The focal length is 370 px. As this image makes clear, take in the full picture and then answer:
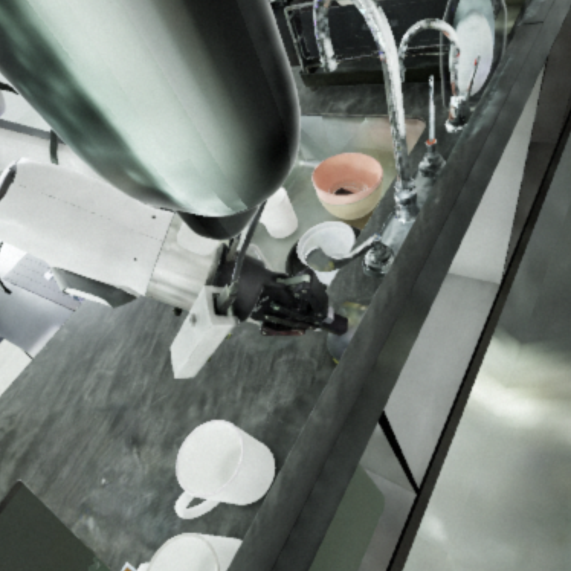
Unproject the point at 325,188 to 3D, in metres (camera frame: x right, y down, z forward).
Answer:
(0.103, -0.205, 0.870)

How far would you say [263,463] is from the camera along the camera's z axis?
1.276 feet

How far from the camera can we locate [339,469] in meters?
0.340

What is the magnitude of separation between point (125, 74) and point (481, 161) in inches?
18.99

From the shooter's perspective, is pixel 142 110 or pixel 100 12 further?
pixel 142 110

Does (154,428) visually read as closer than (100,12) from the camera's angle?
No

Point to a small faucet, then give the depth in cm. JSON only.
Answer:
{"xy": [460, 115], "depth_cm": 66.1}

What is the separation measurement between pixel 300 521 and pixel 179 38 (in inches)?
12.92

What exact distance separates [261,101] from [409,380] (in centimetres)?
116.3

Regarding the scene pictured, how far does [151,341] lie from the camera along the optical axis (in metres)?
0.638

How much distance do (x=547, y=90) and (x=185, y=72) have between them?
185.0 centimetres

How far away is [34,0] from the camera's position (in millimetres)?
141

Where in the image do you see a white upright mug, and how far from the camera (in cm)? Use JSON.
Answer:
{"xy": [226, 470], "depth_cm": 43.5}

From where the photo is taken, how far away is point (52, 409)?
0.625 metres

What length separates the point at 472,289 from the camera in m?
1.292

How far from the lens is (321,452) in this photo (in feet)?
1.027

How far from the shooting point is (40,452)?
1.896 ft

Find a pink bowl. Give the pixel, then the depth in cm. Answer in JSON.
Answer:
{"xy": [325, 171], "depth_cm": 86.6}

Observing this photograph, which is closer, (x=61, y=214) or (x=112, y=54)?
(x=112, y=54)

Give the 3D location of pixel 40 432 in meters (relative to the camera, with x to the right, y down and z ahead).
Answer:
(-0.381, 0.245, 0.604)
